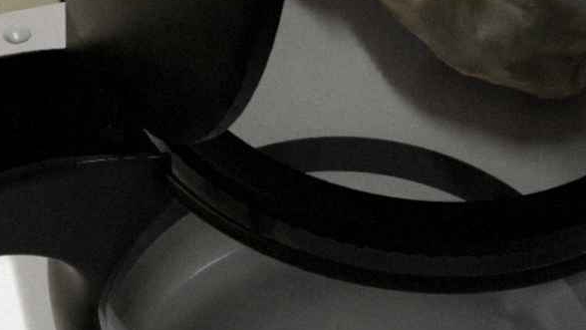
Estimate the distance between the camera and point (315, 272). I need it in m. Number only. 0.181
Which is nearer to us in this shot, point (23, 32) or point (354, 275)? point (354, 275)
What's the range from the camera to point (67, 185) (m)? Number only. 0.185
